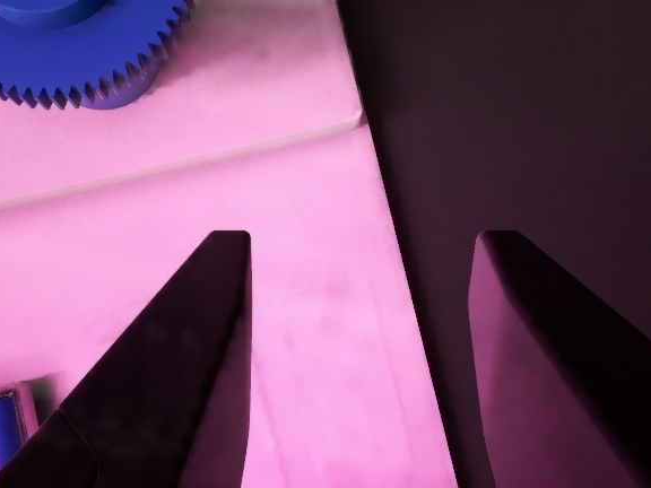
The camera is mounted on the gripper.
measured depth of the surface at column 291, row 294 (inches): 11
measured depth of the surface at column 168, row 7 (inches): 8
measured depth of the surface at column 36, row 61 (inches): 8
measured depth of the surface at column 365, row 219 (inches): 11
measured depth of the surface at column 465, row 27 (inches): 12
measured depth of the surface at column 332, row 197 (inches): 11
